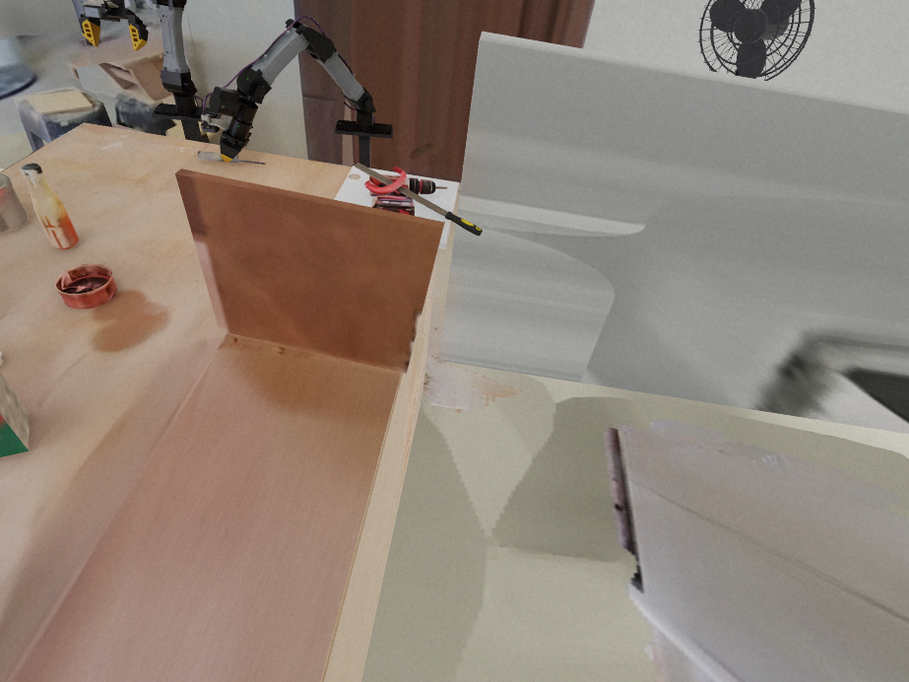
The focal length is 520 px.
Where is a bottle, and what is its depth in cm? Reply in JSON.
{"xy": [56, 210], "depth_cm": 119.2}
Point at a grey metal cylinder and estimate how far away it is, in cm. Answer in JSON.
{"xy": [3, 199], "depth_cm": 123.4}
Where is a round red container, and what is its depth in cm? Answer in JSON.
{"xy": [73, 282], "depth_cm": 116.3}
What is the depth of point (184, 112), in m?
1.83
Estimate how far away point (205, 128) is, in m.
1.57
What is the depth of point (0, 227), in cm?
125.8
